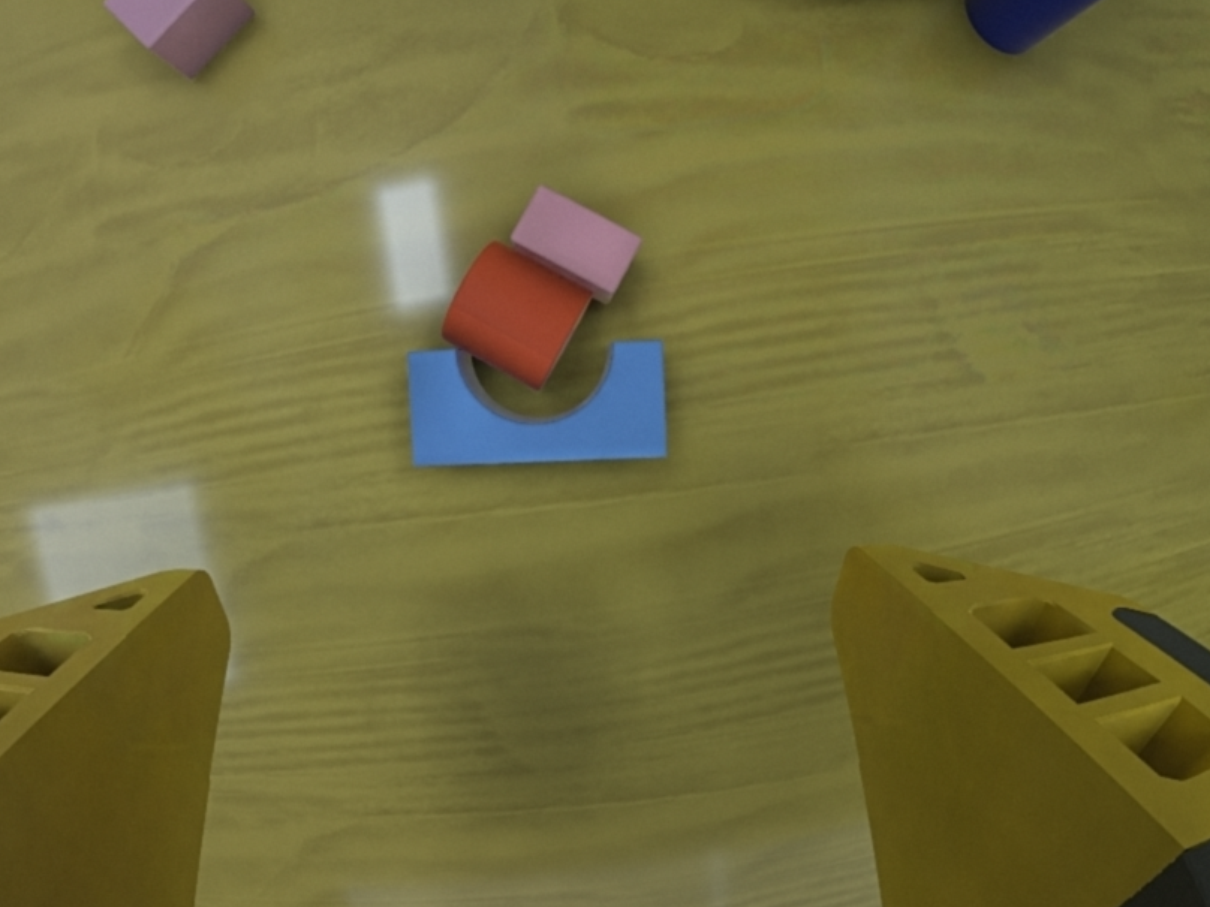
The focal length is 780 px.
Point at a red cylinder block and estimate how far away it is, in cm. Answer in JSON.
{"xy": [524, 328], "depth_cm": 18.2}
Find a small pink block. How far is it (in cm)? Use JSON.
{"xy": [602, 265], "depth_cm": 17.9}
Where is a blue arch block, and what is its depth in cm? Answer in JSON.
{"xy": [455, 407], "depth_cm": 18.5}
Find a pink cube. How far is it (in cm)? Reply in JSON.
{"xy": [178, 9], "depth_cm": 18.3}
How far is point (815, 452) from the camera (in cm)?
20.5
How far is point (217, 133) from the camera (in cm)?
21.4
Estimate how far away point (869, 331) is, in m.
0.201
